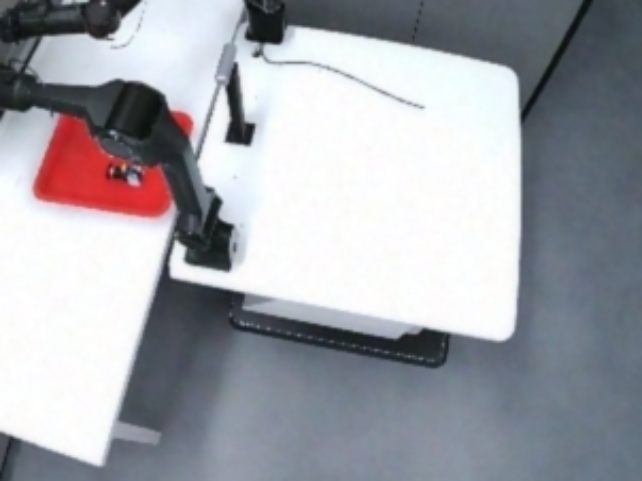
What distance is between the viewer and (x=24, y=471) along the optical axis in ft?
5.076

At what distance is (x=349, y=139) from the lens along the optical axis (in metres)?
1.216

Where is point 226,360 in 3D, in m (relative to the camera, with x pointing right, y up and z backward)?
(-0.296, -0.382, -1.748)

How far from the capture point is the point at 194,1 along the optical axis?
1351 millimetres

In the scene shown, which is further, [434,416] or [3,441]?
[434,416]

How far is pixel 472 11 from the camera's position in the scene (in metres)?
1.639

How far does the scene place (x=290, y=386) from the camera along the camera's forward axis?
68.23 inches

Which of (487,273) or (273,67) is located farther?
(273,67)

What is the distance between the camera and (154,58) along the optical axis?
4.169 feet

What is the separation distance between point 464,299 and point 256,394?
86.6 centimetres

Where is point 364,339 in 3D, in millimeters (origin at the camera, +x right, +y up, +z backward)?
(134, -295, -1683)

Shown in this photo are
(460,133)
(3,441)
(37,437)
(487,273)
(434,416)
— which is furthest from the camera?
(434,416)

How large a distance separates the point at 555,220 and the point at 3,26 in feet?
6.212

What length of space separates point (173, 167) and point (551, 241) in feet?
5.343

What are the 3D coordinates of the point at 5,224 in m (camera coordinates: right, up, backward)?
(-0.678, 0.039, -1.085)

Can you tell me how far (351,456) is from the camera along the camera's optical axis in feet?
5.459

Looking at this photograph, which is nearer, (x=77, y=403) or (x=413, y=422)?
(x=77, y=403)

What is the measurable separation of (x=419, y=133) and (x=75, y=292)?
80.9 cm

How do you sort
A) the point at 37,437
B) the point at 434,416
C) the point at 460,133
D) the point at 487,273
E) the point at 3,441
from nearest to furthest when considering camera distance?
the point at 37,437, the point at 487,273, the point at 460,133, the point at 3,441, the point at 434,416

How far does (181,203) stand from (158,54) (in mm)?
592

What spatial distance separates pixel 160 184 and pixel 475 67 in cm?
80.4

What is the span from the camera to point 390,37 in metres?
1.825

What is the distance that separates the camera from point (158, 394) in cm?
168.8
